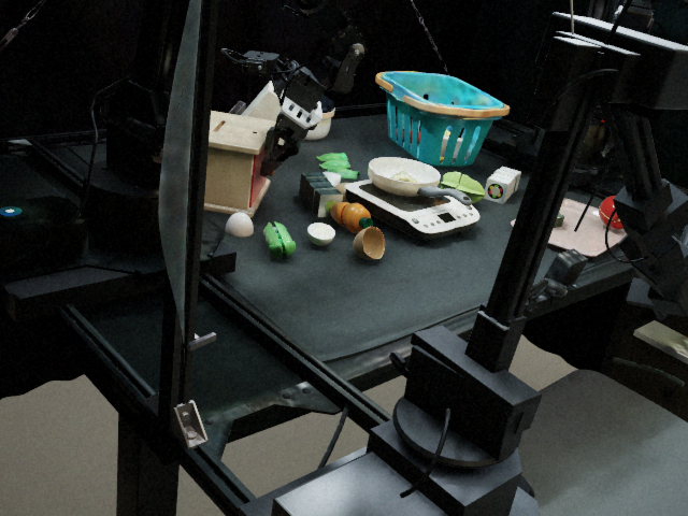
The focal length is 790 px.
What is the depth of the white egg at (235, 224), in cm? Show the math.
Actual size ≈ 3.7 cm
Edge pixels: (225, 224), (252, 224)
Size in the image = 252 − 225 = 27 px
Distance = focal length × actual size ÷ size in the image = 790 × 3.7 ÷ 27 = 108.3 cm
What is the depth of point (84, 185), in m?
0.920
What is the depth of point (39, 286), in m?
0.835
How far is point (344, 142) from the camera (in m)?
1.565
